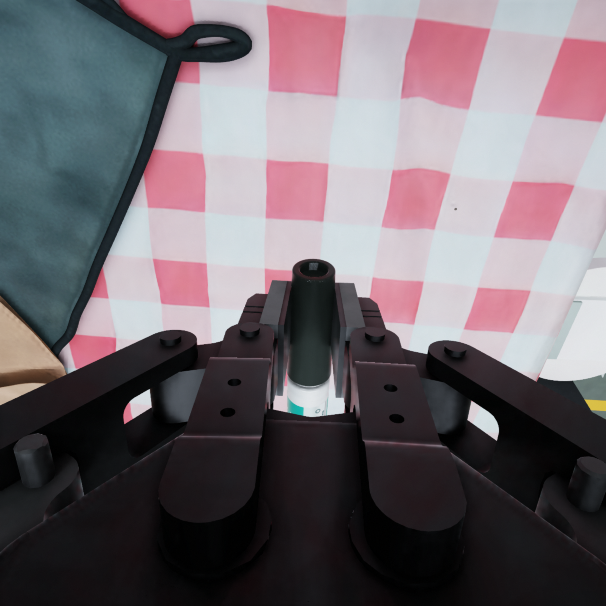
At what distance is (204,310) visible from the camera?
1.218ft

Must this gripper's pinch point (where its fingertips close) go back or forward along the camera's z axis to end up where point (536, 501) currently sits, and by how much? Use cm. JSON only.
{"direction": "back", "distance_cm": 6.5}

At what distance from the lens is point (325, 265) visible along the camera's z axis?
0.482 feet

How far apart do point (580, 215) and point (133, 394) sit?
32.3 centimetres

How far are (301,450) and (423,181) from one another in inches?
10.23

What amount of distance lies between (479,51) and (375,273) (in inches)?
6.06

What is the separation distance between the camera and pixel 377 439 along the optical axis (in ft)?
0.232

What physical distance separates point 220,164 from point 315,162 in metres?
0.062

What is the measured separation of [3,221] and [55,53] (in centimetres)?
12.6

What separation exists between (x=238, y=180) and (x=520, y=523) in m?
0.278

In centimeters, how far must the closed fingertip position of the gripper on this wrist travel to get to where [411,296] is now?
21.9

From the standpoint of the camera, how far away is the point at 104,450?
0.092 metres

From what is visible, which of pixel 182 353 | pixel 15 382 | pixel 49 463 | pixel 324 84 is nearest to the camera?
pixel 49 463

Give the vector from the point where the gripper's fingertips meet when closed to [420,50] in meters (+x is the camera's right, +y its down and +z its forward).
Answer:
(0.063, -0.145, 0.105)

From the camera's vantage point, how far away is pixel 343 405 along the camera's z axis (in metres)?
0.431

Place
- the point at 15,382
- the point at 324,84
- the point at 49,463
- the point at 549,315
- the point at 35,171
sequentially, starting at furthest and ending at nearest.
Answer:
the point at 15,382 > the point at 549,315 > the point at 35,171 > the point at 324,84 > the point at 49,463

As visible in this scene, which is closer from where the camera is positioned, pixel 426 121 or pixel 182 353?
pixel 182 353

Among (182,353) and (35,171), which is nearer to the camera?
(182,353)

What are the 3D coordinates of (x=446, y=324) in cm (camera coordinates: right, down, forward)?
(11.5, 1.7, 36.9)

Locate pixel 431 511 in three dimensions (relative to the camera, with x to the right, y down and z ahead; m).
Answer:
(0.015, 0.025, 0.055)

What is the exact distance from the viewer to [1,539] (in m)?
0.067

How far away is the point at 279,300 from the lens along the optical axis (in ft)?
0.446

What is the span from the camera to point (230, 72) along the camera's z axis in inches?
10.62

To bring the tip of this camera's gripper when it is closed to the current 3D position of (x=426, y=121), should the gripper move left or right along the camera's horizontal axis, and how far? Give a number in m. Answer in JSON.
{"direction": "right", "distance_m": 0.072}

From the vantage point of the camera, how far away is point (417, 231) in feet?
1.060

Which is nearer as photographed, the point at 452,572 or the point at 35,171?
the point at 452,572

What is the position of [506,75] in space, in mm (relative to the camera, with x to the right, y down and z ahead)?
(117, -131, 266)
